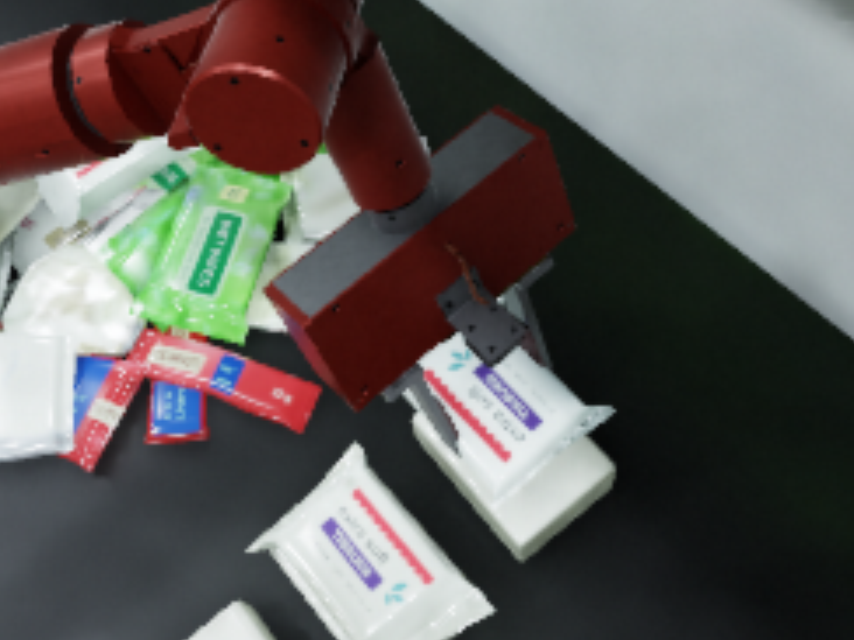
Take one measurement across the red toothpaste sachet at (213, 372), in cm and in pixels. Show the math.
Real span ≈ 14.7 cm
Opposite edges: (137, 345), (311, 408)
Span in the image = √((311 - 137)² + (408 - 345)²) = 185 px
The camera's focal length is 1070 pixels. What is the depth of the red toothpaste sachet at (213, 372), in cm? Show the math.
Depth = focal length · real span / span in the image = 1070 · 14.7 / 185 = 85.0 cm
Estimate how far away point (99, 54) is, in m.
0.439
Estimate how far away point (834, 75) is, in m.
0.611
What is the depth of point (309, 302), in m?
0.526
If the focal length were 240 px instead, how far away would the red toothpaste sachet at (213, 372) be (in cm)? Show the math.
Depth = focal length · real span / span in the image = 240 · 14.7 / 185 = 19.1 cm
